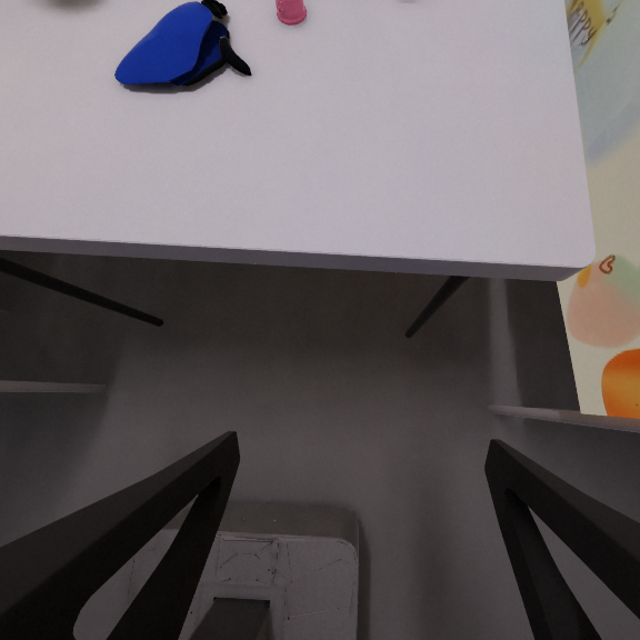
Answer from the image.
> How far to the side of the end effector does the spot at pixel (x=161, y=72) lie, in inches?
It comes to 9.0 in left.
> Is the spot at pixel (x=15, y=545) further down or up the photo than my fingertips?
The spot at pixel (x=15, y=545) is further down in the photo.
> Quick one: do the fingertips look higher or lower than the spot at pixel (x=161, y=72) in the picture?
The fingertips are lower in the picture.
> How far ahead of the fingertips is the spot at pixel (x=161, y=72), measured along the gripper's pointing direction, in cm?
About 31.9 cm.
